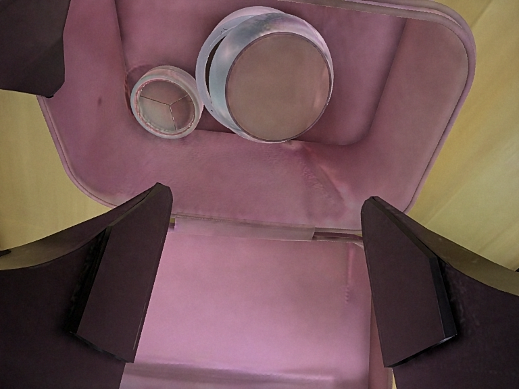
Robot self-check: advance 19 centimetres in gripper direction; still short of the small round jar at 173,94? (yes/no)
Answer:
No.
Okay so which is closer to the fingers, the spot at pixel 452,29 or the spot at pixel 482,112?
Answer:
The spot at pixel 452,29.
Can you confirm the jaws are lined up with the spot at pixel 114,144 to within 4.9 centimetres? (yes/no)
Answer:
No.
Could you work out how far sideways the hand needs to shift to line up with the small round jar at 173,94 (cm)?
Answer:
Left by 6.5 centimetres.
